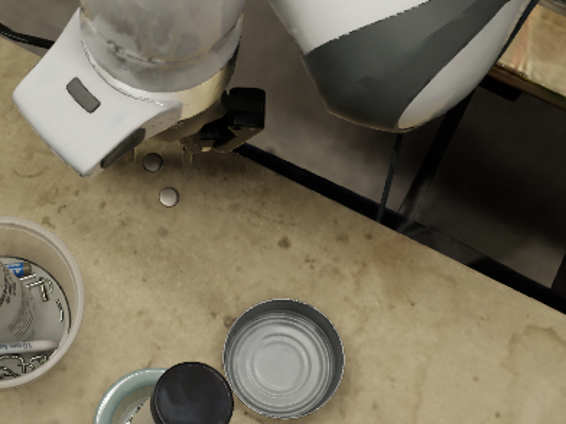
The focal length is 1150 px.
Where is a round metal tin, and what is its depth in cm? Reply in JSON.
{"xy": [270, 342], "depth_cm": 84.0}
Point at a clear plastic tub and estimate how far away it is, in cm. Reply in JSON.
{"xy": [22, 238], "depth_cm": 80.6}
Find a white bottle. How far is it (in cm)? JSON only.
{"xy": [3, 310], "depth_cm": 74.2}
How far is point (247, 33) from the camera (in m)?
1.884
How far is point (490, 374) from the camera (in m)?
0.843
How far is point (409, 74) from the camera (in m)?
0.527
